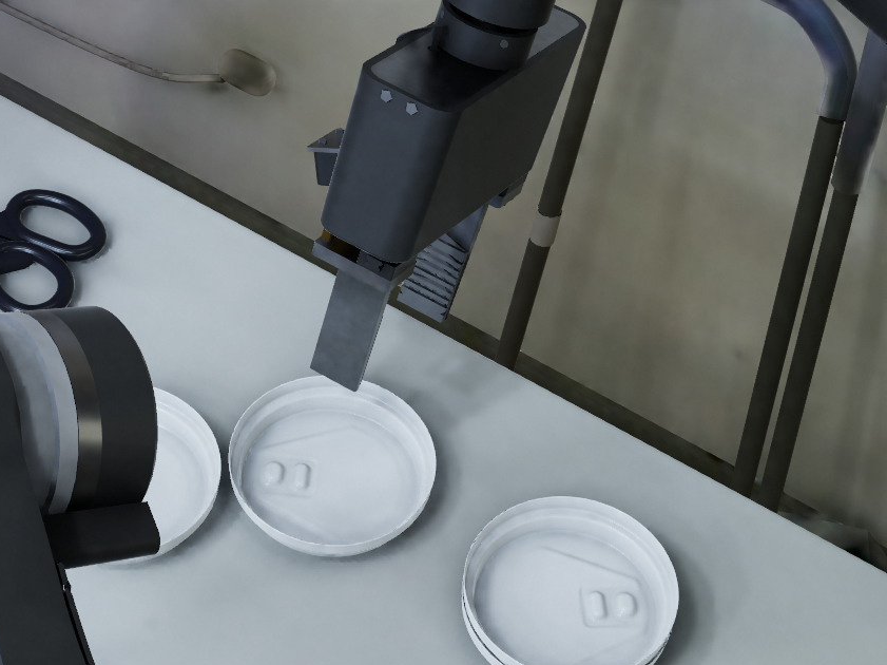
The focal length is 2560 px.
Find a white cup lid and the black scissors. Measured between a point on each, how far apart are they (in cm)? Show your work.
White cup lid: pixel (531, 591), depth ≈ 111.7 cm
Black scissors: pixel (10, 254), depth ≈ 121.6 cm
Offset in the image plane ≈ 28.4 cm
Depth offset = 121.6 - 111.7 = 9.9 cm
Straight-line distance = √(offset in the image plane² + depth offset²) = √(28.4² + 9.9²) = 30.1 cm
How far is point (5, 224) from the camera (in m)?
1.227
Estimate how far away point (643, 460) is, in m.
1.174
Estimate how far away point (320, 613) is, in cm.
111.6
